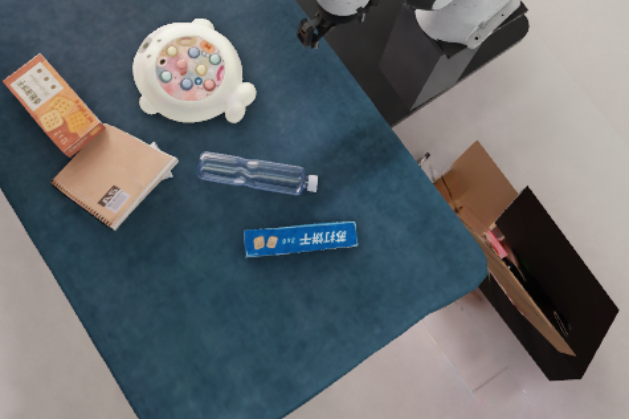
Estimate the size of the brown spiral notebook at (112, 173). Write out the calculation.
True span ≈ 17.0 cm
Opposite edges: (81, 208), (142, 140)
Span in the image = √((142 - 81)² + (208 - 140)²) = 91 px
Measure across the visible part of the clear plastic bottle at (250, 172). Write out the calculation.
True span ≈ 21.4 cm
Opposite edges: (198, 164), (308, 182)
Span in the image = √((308 - 198)² + (182 - 164)²) = 111 px
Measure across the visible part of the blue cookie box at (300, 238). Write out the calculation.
True span ≈ 21.1 cm
Opposite edges: (245, 244), (355, 233)
Span in the image = √((355 - 245)² + (244 - 233)²) = 111 px
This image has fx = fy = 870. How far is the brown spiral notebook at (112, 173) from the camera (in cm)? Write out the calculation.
Distance from the camera = focal length · true span / span in the image = 870 · 17.0 / 91 = 162.5 cm
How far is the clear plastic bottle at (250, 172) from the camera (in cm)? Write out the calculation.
Distance from the camera = focal length · true span / span in the image = 870 · 21.4 / 111 = 167.7 cm
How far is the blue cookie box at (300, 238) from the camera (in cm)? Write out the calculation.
Distance from the camera = focal length · true span / span in the image = 870 · 21.1 / 111 = 165.4 cm
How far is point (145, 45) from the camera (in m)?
1.77
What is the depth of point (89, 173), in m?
1.67
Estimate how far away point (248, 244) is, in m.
1.65
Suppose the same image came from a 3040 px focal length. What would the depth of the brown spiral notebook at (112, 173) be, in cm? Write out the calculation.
Distance from the camera = focal length · true span / span in the image = 3040 · 17.0 / 91 = 567.9 cm
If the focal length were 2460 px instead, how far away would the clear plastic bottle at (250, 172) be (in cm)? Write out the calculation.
Distance from the camera = focal length · true span / span in the image = 2460 · 21.4 / 111 = 474.3 cm
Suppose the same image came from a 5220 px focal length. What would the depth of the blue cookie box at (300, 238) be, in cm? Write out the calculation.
Distance from the camera = focal length · true span / span in the image = 5220 · 21.1 / 111 = 992.3 cm
